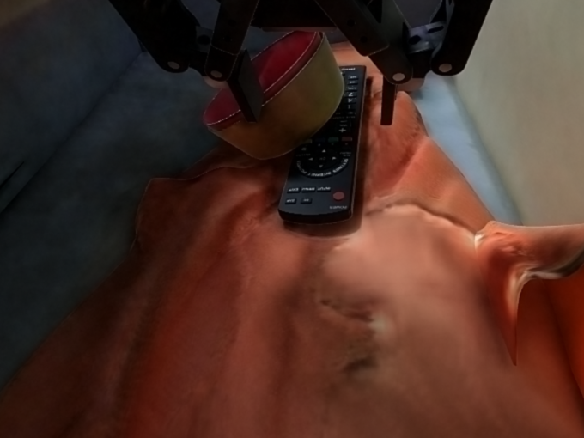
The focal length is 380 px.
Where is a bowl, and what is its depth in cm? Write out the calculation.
Position in the image: (321, 101)
Edges: (239, 149), (337, 65)
Apparent span = √((337 − 239)² + (149 − 65)²) = 129 px
Actual span ≈ 10.1 cm
Depth = focal length × actual span / apparent span = 380 × 10.1 / 129 = 29.8 cm
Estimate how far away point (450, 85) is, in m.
0.433
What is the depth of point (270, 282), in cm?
20.3
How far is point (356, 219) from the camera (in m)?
0.255
